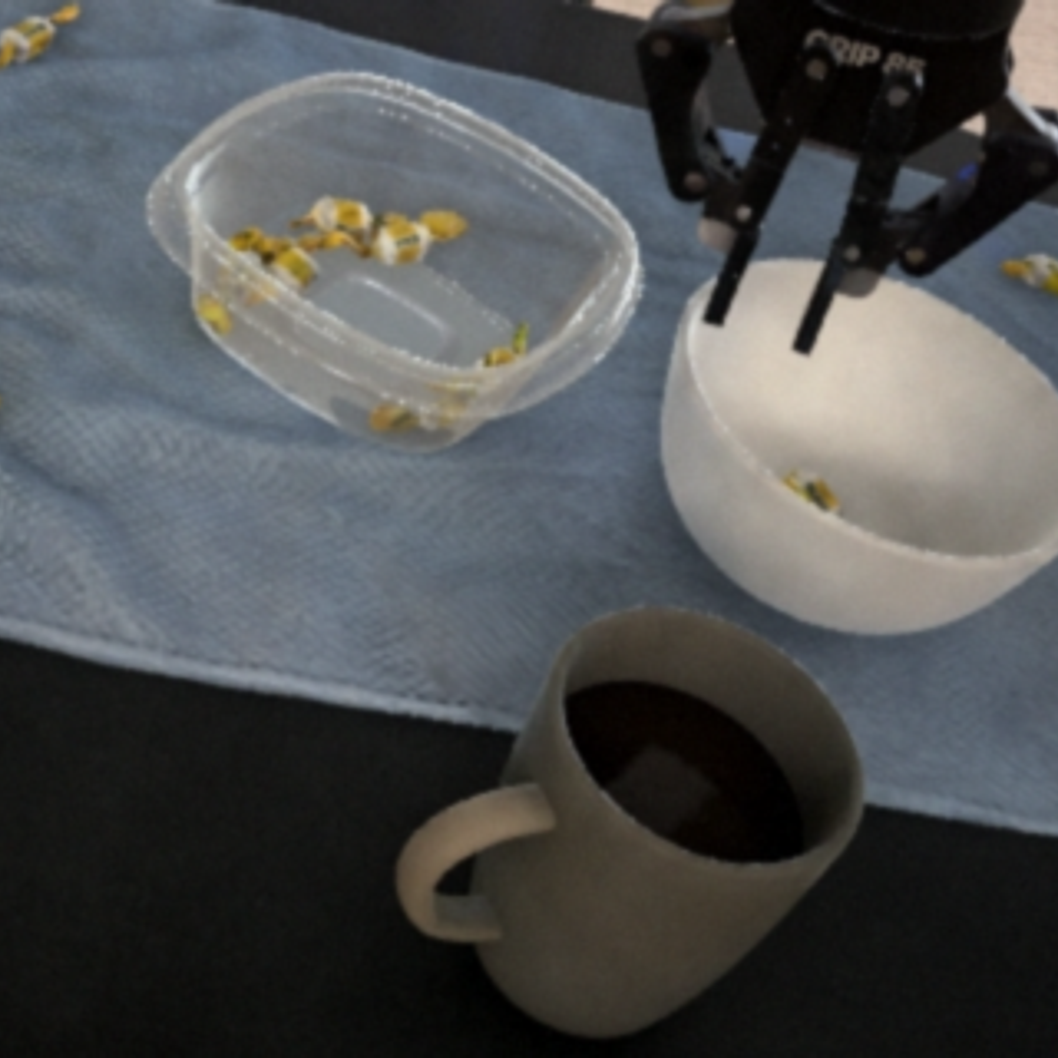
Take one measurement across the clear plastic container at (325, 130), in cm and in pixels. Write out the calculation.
True size ≈ 17.1 cm
Edge pixels: (201, 132), (572, 379)
Size in pixels = √((572 − 201)² + (379 − 132)²) = 446 px
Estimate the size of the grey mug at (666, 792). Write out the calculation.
True size ≈ 12.7 cm
Edge pixels: (506, 995), (780, 650)
Size in pixels = √((780 − 506)² + (995 − 650)²) = 441 px
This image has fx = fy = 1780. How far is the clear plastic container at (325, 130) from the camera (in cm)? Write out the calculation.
Depth = focal length × true size ÷ size in pixels = 1780 × 17.1 ÷ 446 = 68.2 cm
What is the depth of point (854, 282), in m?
0.581
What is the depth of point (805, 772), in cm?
49.7
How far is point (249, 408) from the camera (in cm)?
67.4
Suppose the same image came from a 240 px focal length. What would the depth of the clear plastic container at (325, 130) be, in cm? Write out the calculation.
Depth = focal length × true size ÷ size in pixels = 240 × 17.1 ÷ 446 = 9.2 cm
